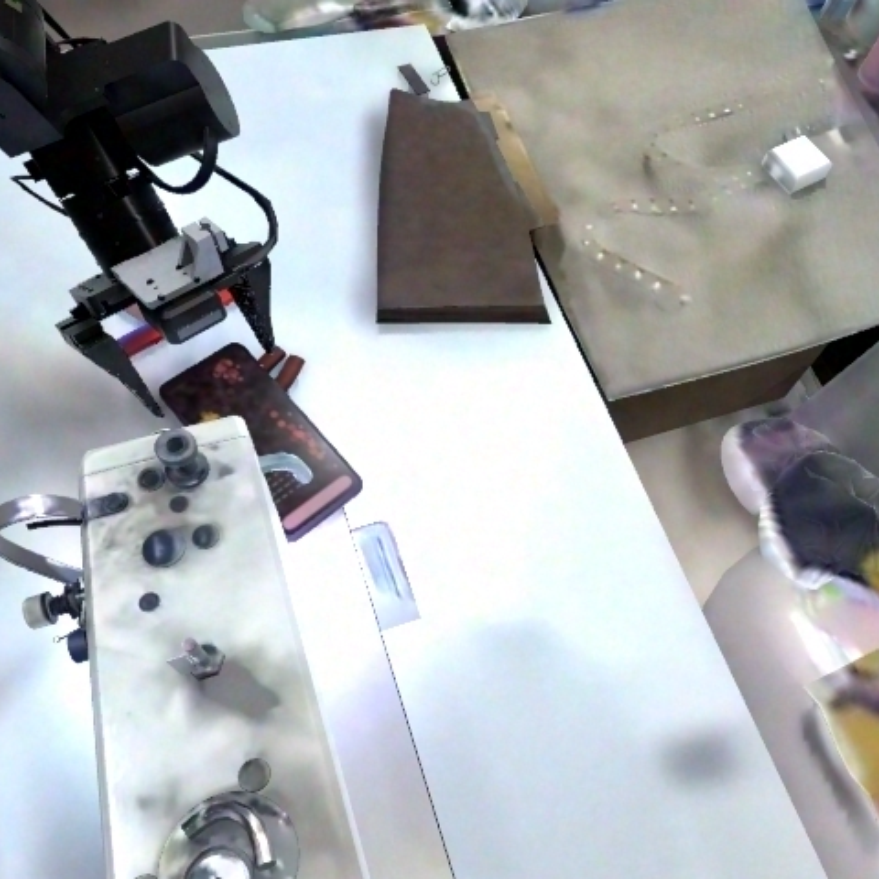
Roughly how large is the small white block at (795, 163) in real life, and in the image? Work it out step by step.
Actual size ≈ 5.6 cm
Endpoints: (777, 181), (815, 146)
Size in pixels = sqrt((815 - 777)^2 + (181 - 146)^2) = 52 px
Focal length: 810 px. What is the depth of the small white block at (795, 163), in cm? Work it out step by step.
Depth = focal length * actual size / size in pixels = 810 * 5.6 / 52 = 87.2 cm
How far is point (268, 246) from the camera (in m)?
0.542
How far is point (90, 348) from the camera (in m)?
0.523
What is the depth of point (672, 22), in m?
0.961
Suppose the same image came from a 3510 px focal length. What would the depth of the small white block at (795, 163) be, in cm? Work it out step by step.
Depth = focal length * actual size / size in pixels = 3510 * 5.6 / 52 = 378.0 cm
